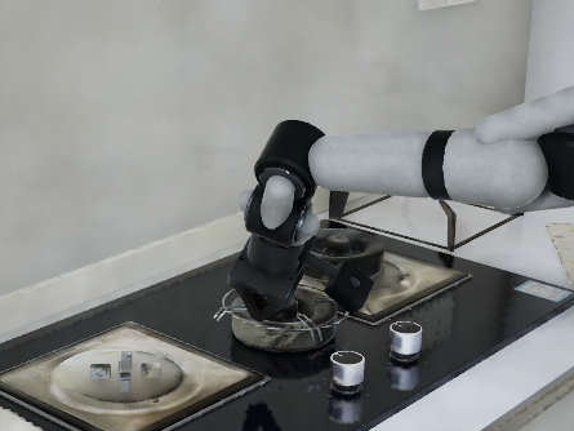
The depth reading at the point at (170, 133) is 1.7 m.
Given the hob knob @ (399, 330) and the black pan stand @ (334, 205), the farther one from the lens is the black pan stand.
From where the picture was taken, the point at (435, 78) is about 2.2 m away.
